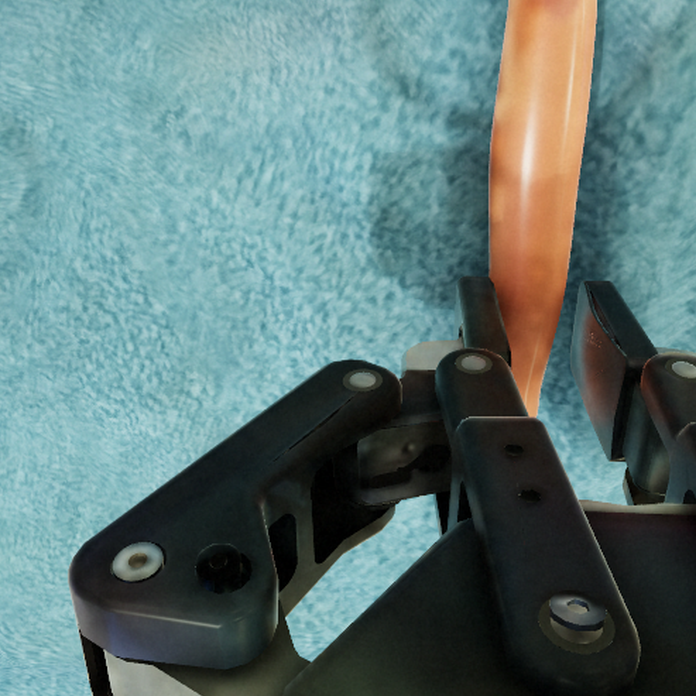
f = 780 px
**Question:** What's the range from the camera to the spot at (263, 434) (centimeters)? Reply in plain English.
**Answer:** The depth is 11.0 centimeters.

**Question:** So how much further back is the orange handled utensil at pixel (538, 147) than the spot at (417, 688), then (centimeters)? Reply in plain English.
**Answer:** Estimated 7.1 centimeters.

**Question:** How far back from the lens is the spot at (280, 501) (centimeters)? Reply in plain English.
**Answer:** About 10.4 centimeters.

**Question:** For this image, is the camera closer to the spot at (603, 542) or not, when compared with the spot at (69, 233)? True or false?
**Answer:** True.

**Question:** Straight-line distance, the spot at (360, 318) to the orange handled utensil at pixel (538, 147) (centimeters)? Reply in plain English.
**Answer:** Close to 5.9 centimeters.

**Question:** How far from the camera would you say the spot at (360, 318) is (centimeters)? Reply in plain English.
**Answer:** Depth: 18.4 centimeters.

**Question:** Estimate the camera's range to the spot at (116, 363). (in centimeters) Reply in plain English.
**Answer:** 19.6 centimeters.

